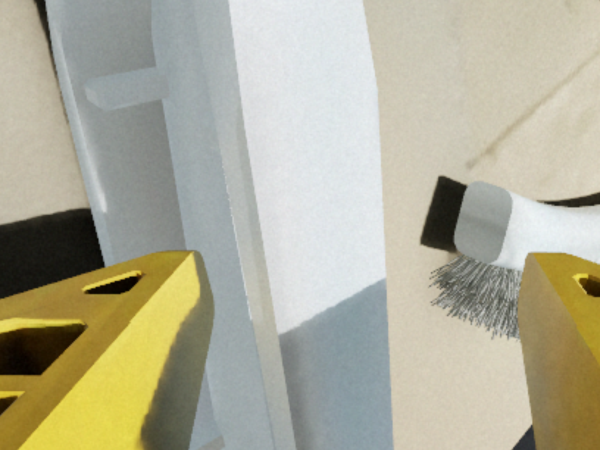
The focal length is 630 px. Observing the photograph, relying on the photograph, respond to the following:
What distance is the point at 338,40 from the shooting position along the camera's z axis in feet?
0.212

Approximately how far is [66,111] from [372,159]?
0.061 metres

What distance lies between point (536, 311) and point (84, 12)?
79 millimetres

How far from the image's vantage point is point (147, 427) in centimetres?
7.7

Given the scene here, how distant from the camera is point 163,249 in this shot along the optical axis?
0.415ft

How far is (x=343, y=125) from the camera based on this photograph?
0.227 ft

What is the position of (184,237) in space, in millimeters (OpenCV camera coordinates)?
(-22, 2, 128)

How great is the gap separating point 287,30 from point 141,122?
0.059m

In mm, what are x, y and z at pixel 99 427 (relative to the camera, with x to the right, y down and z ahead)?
(-19, 19, 65)

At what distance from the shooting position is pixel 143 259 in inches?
3.40

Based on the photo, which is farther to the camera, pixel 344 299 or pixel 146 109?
pixel 146 109

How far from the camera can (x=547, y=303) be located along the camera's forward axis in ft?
0.243

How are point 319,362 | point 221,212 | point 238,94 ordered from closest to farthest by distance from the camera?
point 238,94, point 319,362, point 221,212

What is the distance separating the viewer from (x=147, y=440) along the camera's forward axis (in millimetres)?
77

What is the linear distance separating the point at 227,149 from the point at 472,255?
0.113m

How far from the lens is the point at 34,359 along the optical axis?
0.077 metres

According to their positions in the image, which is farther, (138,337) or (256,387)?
(256,387)
